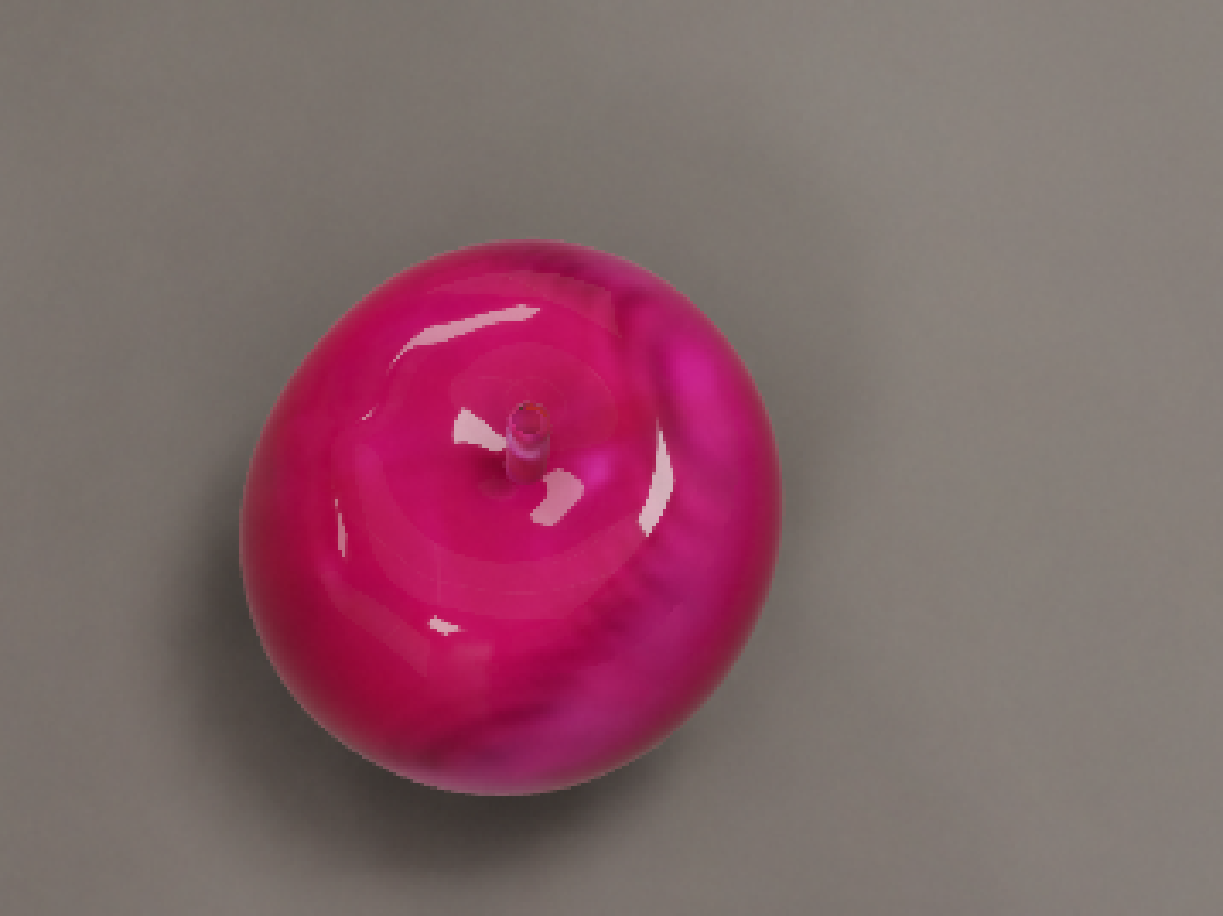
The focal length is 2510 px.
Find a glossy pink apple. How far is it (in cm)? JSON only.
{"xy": [561, 616], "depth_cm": 34.1}
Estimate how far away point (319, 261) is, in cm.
43.3
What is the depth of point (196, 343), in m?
0.424
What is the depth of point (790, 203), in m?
0.446
